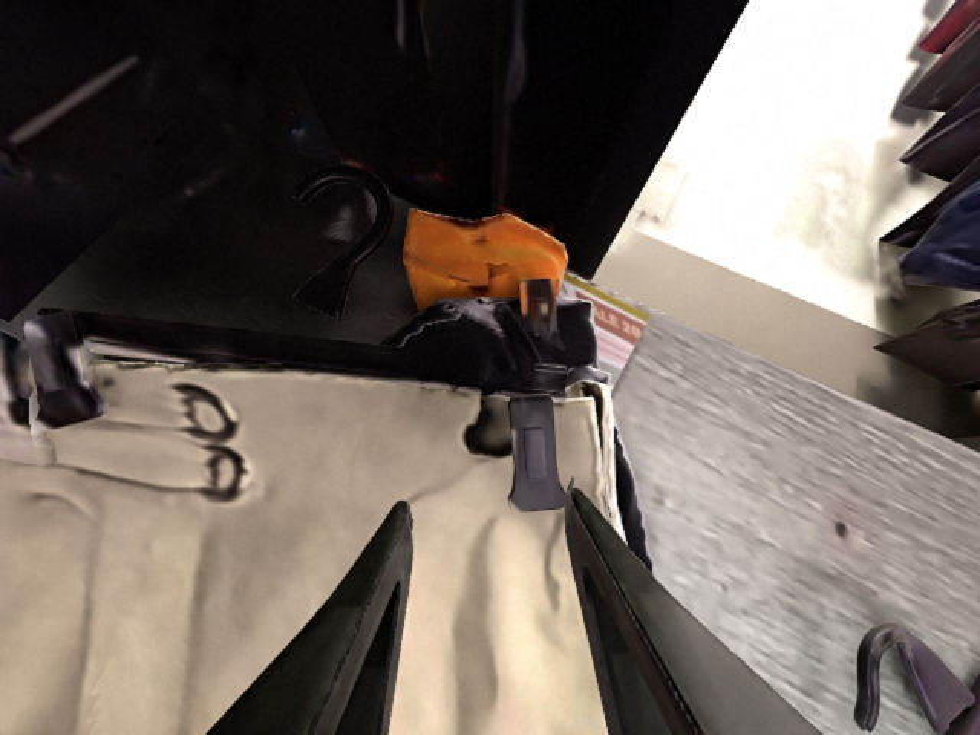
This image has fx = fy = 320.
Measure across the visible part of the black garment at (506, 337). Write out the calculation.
True size ≈ 13.3 cm
Edges: (392, 362), (594, 319)
Size in the image = √((594 - 392)² + (362 - 319)²) = 207 px
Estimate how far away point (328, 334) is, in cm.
26.0
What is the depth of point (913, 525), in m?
0.222
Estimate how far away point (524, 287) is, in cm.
19.2
